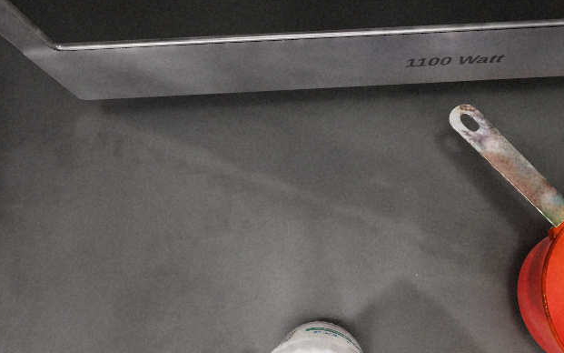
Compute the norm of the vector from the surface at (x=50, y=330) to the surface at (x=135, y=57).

0.167 meters.

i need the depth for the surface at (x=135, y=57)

0.235 meters.

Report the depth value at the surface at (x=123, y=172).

0.296 meters.

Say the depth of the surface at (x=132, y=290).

0.276 meters.

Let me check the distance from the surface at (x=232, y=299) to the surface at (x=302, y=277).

0.043 meters.

